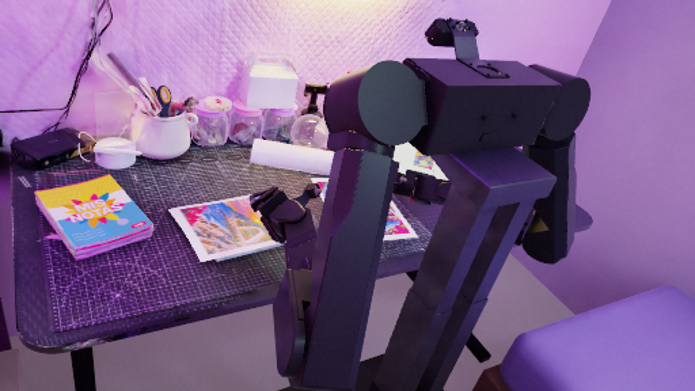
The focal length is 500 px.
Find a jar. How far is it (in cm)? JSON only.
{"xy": [209, 128], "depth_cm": 146.5}
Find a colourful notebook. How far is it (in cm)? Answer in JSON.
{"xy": [78, 213], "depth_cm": 109.3}
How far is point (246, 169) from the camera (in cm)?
144.6
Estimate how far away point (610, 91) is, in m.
2.140
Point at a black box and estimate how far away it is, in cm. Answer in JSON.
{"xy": [61, 145], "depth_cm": 128.1}
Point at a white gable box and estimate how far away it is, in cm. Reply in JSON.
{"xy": [272, 92], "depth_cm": 152.0}
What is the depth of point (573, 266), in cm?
237.8
